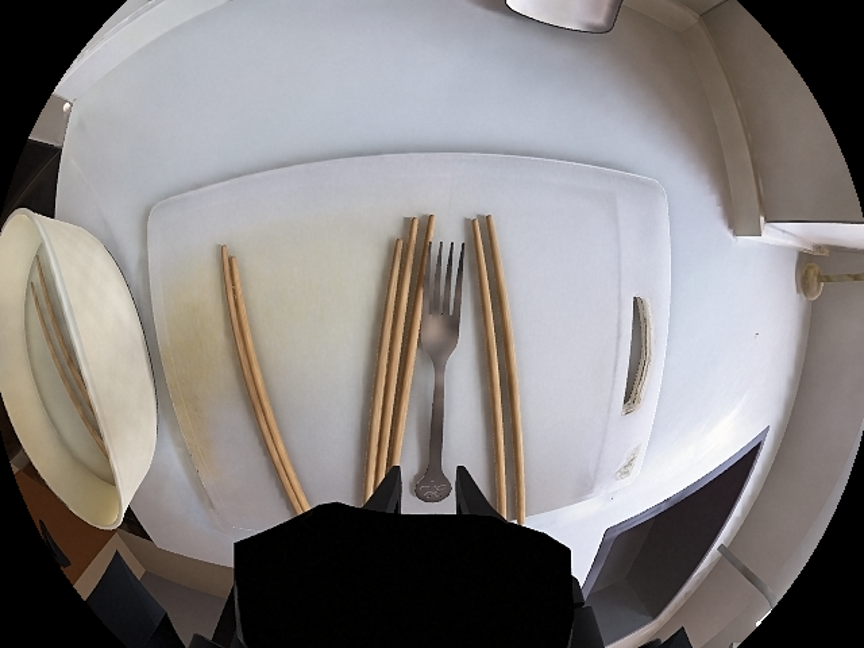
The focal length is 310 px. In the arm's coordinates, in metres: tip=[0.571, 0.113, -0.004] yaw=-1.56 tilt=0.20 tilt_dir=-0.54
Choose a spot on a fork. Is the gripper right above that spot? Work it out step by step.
Fork: at (432, 485)
Where the gripper would land: (418, 406)
Error right in the image ≈ 0.009 m
Error up in the image ≈ -0.063 m
Image right, in the arm's axes = (cos(yaw), sin(yaw)) = (cos(-1.56), sin(-1.56)) = (0.011, -1.000)
Image up, in the arm's axes = (-sin(yaw), cos(yaw)) = (1.000, 0.011)
Move = error right × image right + error up × image up = 0.009 × (0.011, -1.000) + (-0.063) × (1.000, 0.011) = (-0.063, -0.010) m
Goal = tip + move = (0.571, 0.113) + (-0.063, -0.010) = (0.508, 0.103) m
Distance to move = √((-0.063)² + (-0.010)²) = 0.064 m
Lined up (within 0.02 m)? 0.064 ≥ 0.02, so no
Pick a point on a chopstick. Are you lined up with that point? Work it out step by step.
Chopstick: at (512, 392)
Where the gripper would land: (418, 406)
Error right in the image ≈ 0.059 m
Error up in the image ≈ 0.008 m
Image right, in the arm's axes = (cos(yaw), sin(yaw)) = (cos(-1.56), sin(-1.56)) = (0.011, -1.000)
Image up, in the arm's axes = (-sin(yaw), cos(yaw)) = (1.000, 0.011)
Move = error right × image right + error up × image up = 0.059 × (0.011, -1.000) + 0.008 × (1.000, 0.011) = (0.009, -0.059) m
Goal = tip + move = (0.571, 0.113) + (0.009, -0.059) = (0.580, 0.054) m
Distance to move = √(0.009² + (-0.059)²) = 0.060 m
Lined up (within 0.02 m)? 0.060 ≥ 0.02, so no
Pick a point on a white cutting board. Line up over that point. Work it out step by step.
White cutting board: at (583, 434)
Where the gripper would land: (418, 406)
Error right in the image ≈ 0.127 m
Error up in the image ≈ -0.036 m
Image right, in the arm's axes = (cos(yaw), sin(yaw)) = (cos(-1.56), sin(-1.56)) = (0.011, -1.000)
Image up, in the arm's axes = (-sin(yaw), cos(yaw)) = (1.000, 0.011)
Move = error right × image right + error up × image up = 0.127 × (0.011, -1.000) + (-0.036) × (1.000, 0.011) = (-0.035, -0.127) m
Goal = tip + move = (0.571, 0.113) + (-0.035, -0.127) = (0.536, -0.014) m
Distance to move = √((-0.035)² + (-0.127)²) = 0.132 m
Lined up to begin with (within 0.02 m)? 0.132 ≥ 0.02, so no
